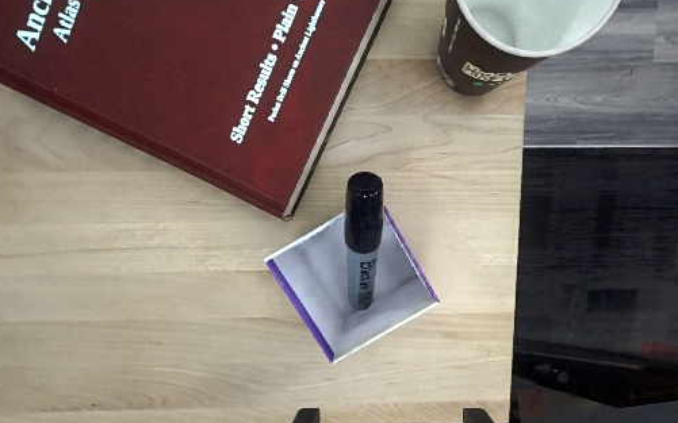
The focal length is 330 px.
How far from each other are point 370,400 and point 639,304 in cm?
133.7

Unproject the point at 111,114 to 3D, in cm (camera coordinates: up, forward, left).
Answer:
(6.3, 26.1, 15.1)

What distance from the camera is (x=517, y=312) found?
1.089 m

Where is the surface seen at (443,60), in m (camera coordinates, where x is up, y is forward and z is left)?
(0.108, 0.248, -0.080)

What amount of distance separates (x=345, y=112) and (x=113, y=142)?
0.190 m

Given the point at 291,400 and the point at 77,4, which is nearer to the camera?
the point at 77,4

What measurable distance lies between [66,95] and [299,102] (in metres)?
0.157

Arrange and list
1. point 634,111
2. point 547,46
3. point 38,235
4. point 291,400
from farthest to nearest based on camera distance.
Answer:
point 634,111 > point 38,235 > point 291,400 > point 547,46

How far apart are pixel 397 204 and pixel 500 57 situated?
0.428ft

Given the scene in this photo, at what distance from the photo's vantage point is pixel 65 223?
310 millimetres

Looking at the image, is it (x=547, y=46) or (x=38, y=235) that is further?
(x=38, y=235)

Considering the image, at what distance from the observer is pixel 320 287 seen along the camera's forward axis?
276 millimetres

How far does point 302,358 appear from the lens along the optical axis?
0.945 ft

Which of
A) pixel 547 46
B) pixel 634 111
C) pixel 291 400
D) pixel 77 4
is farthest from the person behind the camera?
pixel 634 111

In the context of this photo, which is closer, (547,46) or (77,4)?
(547,46)

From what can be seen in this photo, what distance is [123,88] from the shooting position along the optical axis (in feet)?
0.853

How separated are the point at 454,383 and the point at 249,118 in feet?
0.911

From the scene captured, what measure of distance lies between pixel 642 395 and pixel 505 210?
1.255m

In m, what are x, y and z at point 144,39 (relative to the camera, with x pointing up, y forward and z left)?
(0.111, 0.258, 0.125)

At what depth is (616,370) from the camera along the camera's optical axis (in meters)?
0.915

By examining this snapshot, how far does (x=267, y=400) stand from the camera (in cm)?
29.2

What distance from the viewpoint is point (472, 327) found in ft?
0.887

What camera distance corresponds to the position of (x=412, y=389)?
27.7 cm
